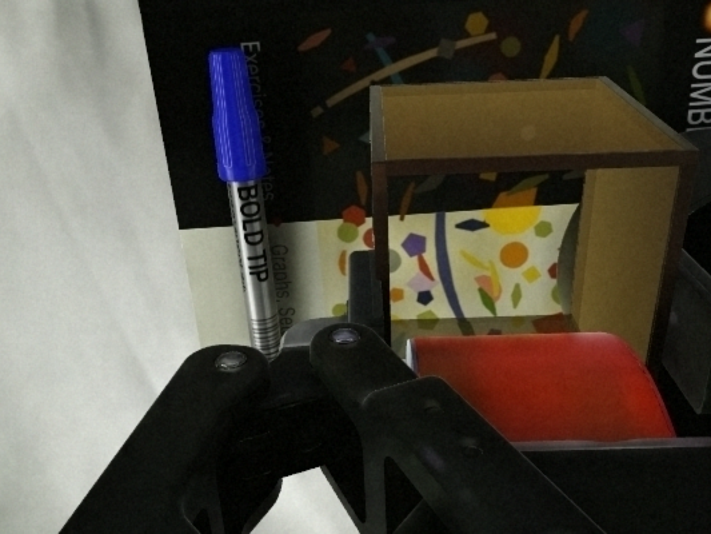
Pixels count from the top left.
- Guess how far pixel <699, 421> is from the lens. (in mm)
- 301 millimetres from the camera.
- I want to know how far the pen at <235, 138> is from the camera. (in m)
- 0.282 metres or so.
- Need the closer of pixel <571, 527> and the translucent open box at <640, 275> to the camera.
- Pixel <571, 527>, by the look of it.
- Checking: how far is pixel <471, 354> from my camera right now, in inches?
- Roughly 6.2 inches from the viewpoint.
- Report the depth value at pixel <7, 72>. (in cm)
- Its depth is about 31.8 centimetres.
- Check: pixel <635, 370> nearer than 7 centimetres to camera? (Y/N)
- N
